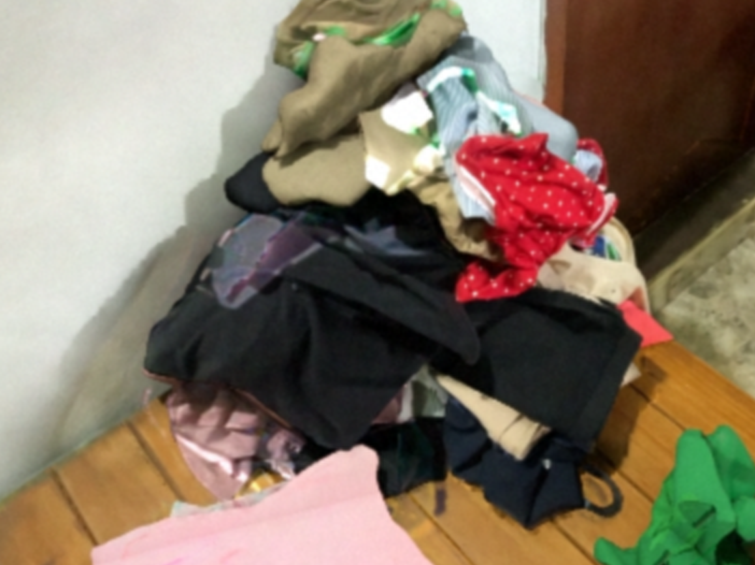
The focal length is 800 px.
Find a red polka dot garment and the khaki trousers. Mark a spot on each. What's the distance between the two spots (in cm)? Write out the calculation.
Red polka dot garment: at (532, 209), depth ≈ 83.9 cm
Khaki trousers: at (371, 54), depth ≈ 84.7 cm
Offset in the image plane ≈ 23.5 cm
Depth offset = 84.7 - 83.9 = 0.8 cm
Total distance = sqrt(offset in the image plane^2 + depth offset^2) = sqrt(23.5^2 + 0.8^2) = 23.5 cm
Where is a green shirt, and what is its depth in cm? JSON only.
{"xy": [713, 514], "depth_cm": 72.8}
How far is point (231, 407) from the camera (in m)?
0.95
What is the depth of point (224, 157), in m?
0.91
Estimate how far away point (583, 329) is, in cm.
93.5
